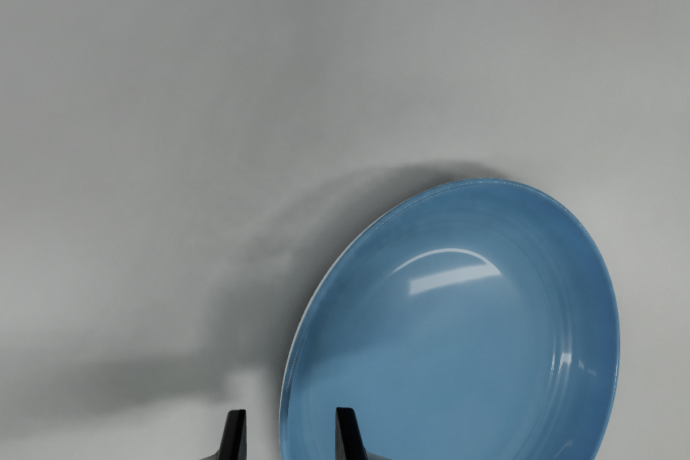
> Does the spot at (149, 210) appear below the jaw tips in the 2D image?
No
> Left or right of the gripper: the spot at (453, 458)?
Right
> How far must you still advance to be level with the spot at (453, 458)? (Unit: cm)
~6.6 centimeters
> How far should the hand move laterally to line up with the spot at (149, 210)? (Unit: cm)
Left: 5.6 centimeters
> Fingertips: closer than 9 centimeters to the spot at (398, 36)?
No
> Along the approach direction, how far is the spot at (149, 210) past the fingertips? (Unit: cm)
~1.9 centimeters
